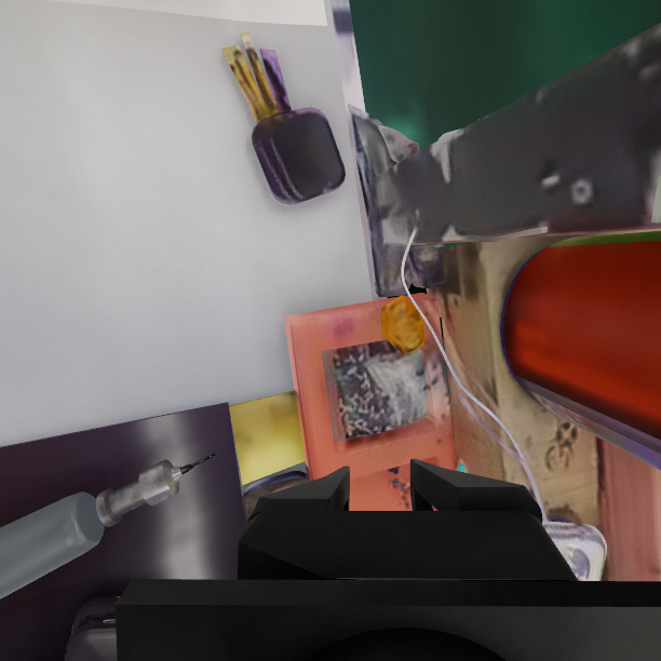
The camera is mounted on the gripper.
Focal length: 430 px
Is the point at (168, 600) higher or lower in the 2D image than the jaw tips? lower
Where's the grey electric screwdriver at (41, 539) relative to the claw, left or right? left
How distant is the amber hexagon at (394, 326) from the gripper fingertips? around 8.1 cm
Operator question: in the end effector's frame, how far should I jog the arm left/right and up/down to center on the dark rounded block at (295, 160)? 4.4 cm left; 14.4 cm up
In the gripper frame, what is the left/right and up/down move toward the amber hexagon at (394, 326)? 1.1 cm right; 5.3 cm up
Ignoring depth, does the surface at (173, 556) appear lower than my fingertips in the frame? yes
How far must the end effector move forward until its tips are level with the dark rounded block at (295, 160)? around 6.7 cm
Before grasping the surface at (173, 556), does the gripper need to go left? yes
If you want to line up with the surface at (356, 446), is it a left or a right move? left
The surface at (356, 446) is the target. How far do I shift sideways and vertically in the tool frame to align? 1.0 cm left; 1.5 cm down
